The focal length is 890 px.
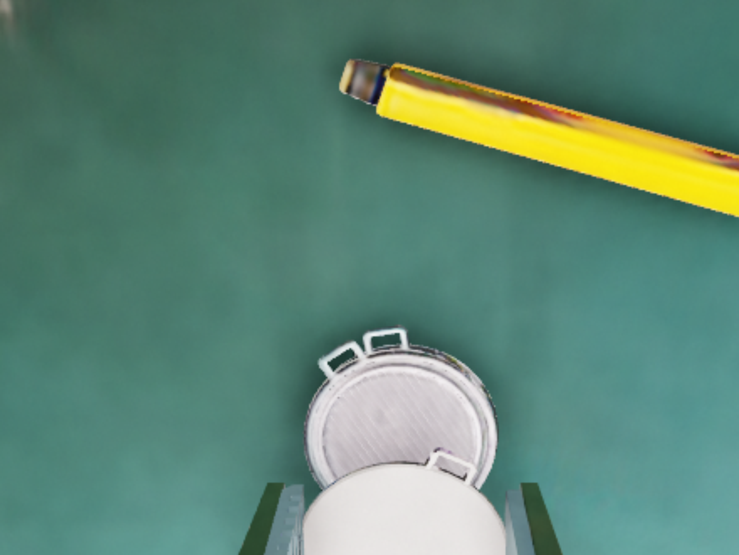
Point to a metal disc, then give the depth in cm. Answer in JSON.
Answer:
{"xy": [370, 350], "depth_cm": 19.2}

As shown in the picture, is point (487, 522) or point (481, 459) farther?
point (481, 459)

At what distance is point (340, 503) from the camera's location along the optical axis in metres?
0.175

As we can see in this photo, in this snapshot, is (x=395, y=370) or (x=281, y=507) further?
(x=395, y=370)

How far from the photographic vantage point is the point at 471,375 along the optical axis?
0.192 metres

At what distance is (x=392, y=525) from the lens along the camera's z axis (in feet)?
0.576

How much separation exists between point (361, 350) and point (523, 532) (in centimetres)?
5.1

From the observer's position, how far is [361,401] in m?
0.193

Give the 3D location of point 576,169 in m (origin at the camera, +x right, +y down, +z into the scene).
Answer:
(0.041, -0.021, 0.174)

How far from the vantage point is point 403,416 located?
19.4 cm

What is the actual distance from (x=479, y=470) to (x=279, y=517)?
1.98 inches

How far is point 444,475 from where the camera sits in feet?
0.560

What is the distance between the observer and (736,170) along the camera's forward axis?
172mm

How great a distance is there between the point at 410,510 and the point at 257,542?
3.1 cm

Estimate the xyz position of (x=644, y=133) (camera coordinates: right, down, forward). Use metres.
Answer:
(0.054, -0.028, 0.171)

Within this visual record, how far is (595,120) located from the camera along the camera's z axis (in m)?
0.171

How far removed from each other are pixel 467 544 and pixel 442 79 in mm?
91
